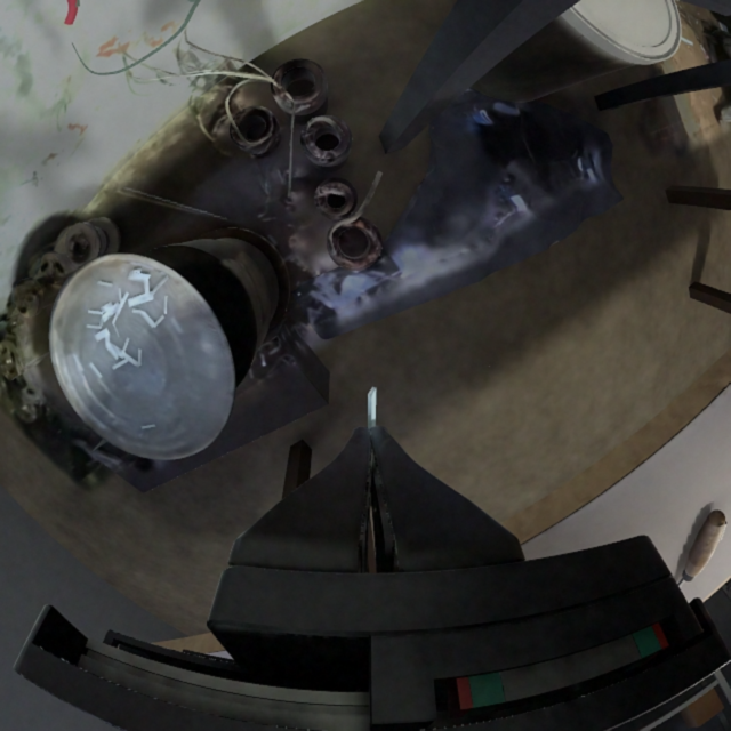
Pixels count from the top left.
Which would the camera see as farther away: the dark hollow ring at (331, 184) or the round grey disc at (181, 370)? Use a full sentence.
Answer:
Of the pair the dark hollow ring at (331, 184) and the round grey disc at (181, 370), the one farther out is the dark hollow ring.
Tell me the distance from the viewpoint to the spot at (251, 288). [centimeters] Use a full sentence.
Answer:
Relative to the camera, the spot at (251, 288) sits at a depth of 53.4 cm.
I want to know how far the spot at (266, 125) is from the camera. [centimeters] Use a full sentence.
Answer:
The camera is separated from the spot at (266, 125) by 59.5 cm.
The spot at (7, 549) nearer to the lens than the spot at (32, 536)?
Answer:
Yes
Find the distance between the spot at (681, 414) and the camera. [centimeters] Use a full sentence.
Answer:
In this image, the depth of the spot at (681, 414) is roughly 16.6 cm.
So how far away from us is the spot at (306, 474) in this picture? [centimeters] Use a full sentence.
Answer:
The camera is separated from the spot at (306, 474) by 88.7 cm.
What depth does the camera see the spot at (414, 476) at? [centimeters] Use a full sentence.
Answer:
Measured from the camera, the spot at (414, 476) is 7.5 cm away.
